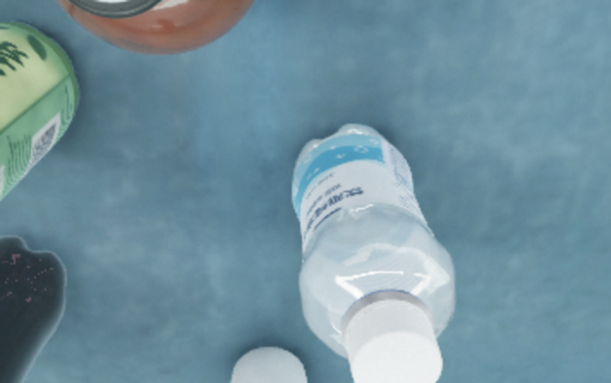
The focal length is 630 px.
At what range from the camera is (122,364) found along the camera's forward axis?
16.00 inches

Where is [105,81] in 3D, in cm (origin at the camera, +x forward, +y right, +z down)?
(33.0, -10.5, -5.7)

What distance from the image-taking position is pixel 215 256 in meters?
0.376

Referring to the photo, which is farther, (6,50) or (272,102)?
(272,102)

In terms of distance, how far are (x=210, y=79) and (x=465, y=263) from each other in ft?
0.607

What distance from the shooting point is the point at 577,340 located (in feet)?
1.349

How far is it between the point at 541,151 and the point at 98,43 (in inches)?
9.56

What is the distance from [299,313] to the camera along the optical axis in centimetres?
39.5

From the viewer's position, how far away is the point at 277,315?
39.5cm

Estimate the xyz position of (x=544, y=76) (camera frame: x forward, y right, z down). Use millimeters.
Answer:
(339, 123, -59)

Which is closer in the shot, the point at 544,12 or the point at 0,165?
the point at 0,165

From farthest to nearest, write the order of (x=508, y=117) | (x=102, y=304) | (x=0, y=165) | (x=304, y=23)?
(x=102, y=304) → (x=508, y=117) → (x=304, y=23) → (x=0, y=165)

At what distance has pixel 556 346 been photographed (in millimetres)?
412

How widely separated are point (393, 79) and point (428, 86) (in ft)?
0.061

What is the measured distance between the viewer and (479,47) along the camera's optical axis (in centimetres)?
33.1

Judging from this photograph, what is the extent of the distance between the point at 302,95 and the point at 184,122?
65 mm

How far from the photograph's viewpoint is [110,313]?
38.9 centimetres
